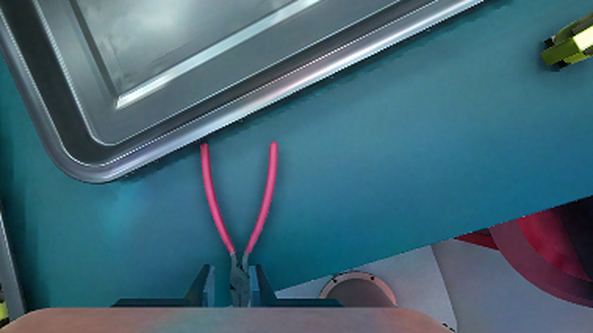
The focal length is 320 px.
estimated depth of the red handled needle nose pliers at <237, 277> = 19 cm
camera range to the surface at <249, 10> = 20 cm
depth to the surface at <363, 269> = 90 cm
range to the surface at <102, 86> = 20 cm
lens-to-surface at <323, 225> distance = 20 cm
